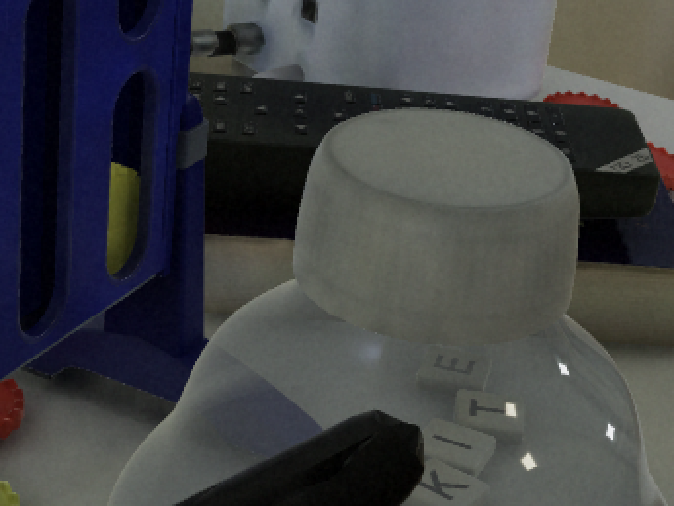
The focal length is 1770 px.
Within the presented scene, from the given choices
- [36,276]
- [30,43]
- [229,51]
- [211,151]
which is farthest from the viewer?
[229,51]

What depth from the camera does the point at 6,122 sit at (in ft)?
1.23

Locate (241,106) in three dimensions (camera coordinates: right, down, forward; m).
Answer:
(-0.029, -0.045, 0.545)

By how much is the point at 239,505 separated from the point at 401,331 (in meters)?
0.07

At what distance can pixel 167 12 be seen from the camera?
0.42m

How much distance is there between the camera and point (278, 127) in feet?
1.75

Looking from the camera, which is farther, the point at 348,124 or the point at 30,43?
the point at 30,43

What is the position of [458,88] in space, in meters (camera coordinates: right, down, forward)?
(0.045, -0.062, 0.662)

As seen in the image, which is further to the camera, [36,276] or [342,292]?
[36,276]

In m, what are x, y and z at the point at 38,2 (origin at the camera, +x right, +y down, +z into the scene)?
(-0.066, -0.055, 0.395)

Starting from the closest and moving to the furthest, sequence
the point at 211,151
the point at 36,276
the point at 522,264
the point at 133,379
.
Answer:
the point at 522,264 → the point at 36,276 → the point at 133,379 → the point at 211,151

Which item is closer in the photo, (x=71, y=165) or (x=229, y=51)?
(x=71, y=165)

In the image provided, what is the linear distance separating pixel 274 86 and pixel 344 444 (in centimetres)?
46.6

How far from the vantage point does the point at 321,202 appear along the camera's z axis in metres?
0.17

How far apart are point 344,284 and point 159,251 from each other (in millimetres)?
290

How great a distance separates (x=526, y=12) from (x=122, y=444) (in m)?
0.27

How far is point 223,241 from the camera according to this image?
525mm

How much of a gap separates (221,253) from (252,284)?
14mm

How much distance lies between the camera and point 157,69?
16.70 inches

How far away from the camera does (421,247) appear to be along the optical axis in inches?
6.32

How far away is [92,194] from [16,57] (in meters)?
0.05

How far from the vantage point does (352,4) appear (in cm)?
62.8

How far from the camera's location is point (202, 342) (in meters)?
0.48
